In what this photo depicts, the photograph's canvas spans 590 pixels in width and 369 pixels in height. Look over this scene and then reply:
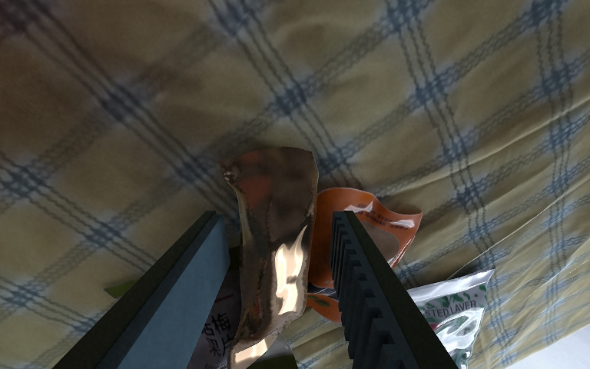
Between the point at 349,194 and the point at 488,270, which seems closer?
the point at 349,194

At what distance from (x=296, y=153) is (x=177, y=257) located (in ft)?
0.169

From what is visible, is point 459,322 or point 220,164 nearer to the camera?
point 220,164

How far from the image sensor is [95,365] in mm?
28

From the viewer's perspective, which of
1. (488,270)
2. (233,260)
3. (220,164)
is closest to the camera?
(220,164)

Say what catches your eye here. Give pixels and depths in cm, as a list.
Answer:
- gold snack packet [273,242]: 6.4 cm

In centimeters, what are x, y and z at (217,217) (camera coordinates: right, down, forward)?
(-2.7, 1.1, 6.7)

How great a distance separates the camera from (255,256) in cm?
7.0

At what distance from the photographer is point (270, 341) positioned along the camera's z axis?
86 millimetres

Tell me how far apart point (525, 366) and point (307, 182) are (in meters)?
0.583

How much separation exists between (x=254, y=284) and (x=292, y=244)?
0.83 inches

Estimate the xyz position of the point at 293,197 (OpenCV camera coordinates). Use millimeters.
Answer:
(0, 5, 69)

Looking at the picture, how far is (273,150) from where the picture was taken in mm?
74

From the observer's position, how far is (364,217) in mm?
94

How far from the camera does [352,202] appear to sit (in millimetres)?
86

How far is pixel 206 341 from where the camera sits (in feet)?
0.282

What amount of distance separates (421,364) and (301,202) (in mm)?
48

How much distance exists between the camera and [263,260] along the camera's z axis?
6.6cm
